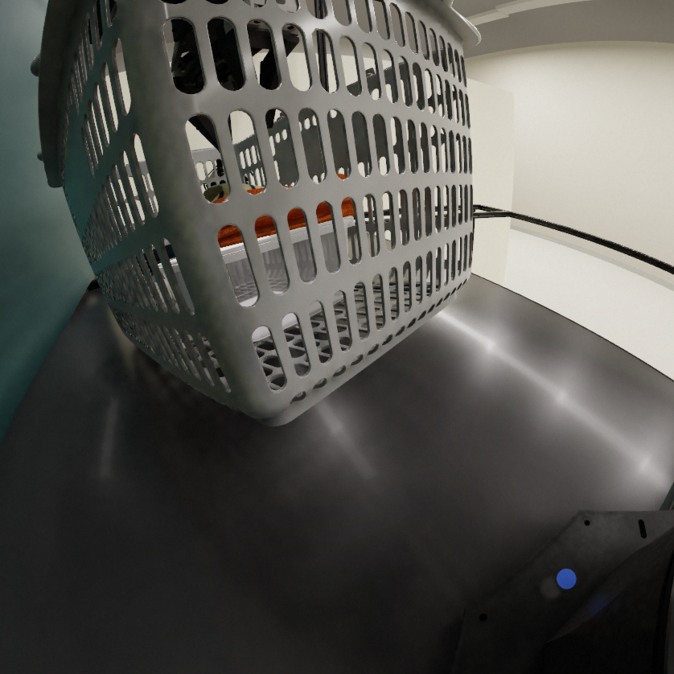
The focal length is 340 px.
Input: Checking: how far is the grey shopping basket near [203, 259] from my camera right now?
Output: 11 centimeters
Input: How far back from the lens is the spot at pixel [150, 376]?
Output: 33 centimeters
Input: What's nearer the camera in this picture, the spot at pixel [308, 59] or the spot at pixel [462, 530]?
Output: the spot at pixel [308, 59]
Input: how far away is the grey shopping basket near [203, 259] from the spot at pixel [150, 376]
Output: 27 centimeters
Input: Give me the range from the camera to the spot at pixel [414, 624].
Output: 12 centimeters
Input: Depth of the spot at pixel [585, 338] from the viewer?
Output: 34 centimeters
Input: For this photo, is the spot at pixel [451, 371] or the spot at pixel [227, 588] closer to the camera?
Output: the spot at pixel [227, 588]
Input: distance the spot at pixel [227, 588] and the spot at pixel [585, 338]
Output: 44 centimeters
